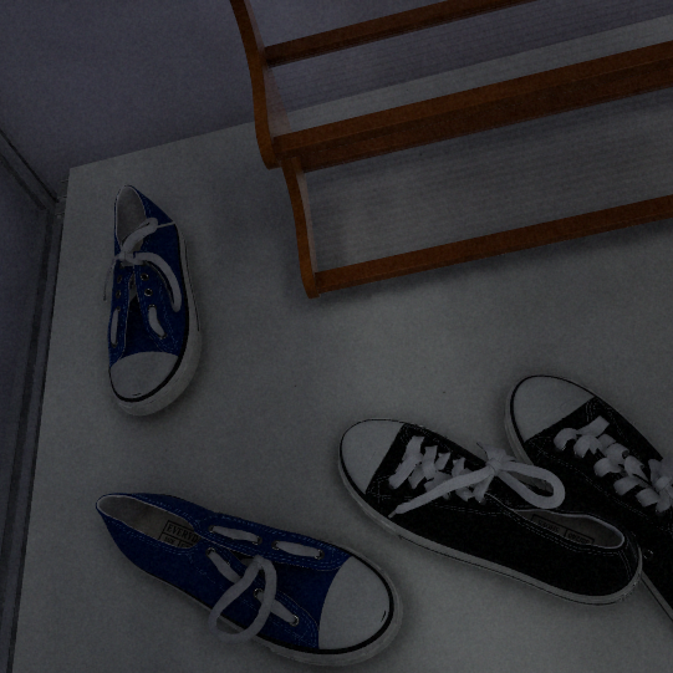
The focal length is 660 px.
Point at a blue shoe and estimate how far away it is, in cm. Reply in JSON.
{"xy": [154, 269], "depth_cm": 67.4}
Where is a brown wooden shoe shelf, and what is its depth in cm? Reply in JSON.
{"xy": [355, 115], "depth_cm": 55.4}
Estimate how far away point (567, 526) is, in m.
0.491
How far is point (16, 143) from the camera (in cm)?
83.4
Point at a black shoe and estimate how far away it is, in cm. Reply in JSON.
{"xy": [447, 499], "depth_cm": 49.0}
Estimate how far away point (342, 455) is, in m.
0.565
